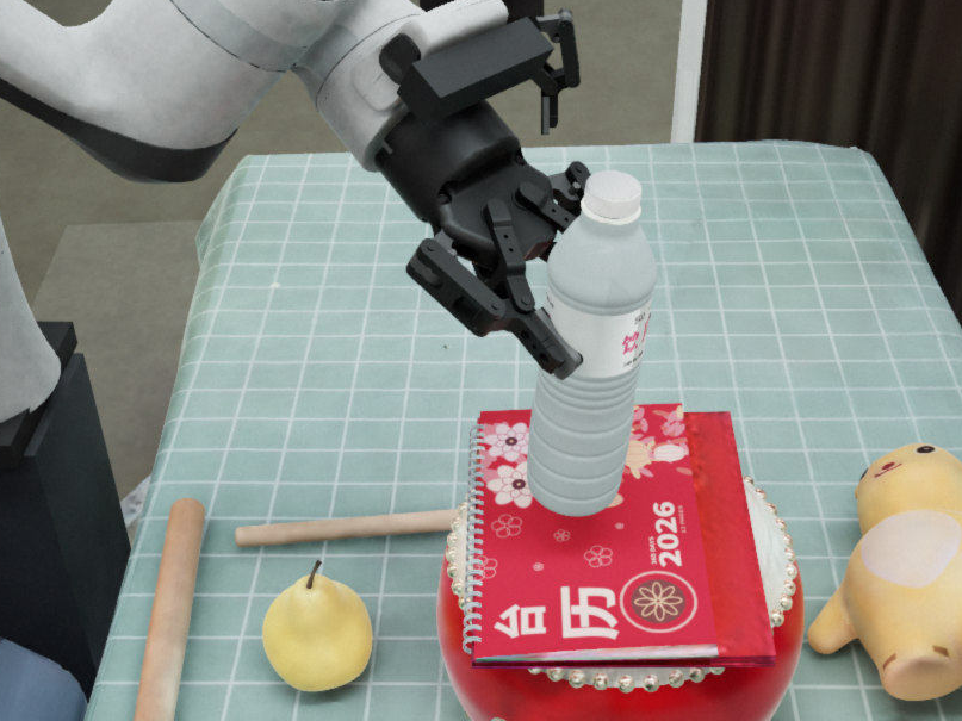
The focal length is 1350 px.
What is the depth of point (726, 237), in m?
1.40
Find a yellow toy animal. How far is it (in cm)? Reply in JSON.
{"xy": [908, 598], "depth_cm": 88.3}
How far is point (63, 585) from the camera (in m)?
1.23
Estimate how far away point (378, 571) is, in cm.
102.3
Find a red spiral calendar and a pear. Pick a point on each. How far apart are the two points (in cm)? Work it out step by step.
Red spiral calendar: pixel (647, 548), depth ≈ 84.1 cm
Pear: pixel (333, 639), depth ≈ 90.1 cm
Difference in the image plane ≈ 21.6 cm
Depth difference = 90.1 − 84.1 = 6.0 cm
Straight-line distance = √(difference in the image plane² + depth difference²) = √(21.6² + 6.0²) = 22.4 cm
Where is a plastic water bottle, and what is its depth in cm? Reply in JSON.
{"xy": [595, 309], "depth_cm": 71.8}
